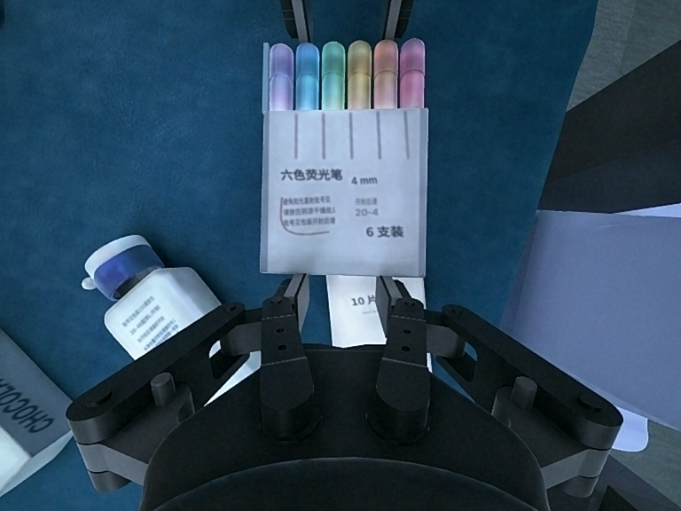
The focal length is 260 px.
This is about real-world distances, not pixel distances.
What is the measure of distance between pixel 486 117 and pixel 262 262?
0.230m

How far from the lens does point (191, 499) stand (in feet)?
0.091

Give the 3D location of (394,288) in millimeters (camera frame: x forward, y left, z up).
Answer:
(131, -27, -17)

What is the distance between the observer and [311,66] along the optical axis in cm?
15.2

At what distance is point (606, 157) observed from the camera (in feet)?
1.139

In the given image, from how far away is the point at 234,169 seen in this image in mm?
232

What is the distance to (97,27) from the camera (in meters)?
0.232

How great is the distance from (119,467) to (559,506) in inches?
15.14

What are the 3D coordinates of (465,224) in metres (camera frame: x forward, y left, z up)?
(0.232, -0.111, 0.027)

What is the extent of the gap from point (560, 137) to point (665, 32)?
1.174m

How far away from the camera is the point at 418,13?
0.231 metres

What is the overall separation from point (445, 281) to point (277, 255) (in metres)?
0.156

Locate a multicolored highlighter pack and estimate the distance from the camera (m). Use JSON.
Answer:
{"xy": [321, 181], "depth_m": 0.149}

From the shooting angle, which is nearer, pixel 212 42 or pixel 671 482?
pixel 212 42

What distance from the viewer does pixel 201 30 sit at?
0.760 feet

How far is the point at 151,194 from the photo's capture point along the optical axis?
23.3 centimetres

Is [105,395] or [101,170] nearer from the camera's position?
[105,395]

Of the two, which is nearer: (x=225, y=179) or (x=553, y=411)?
(x=553, y=411)
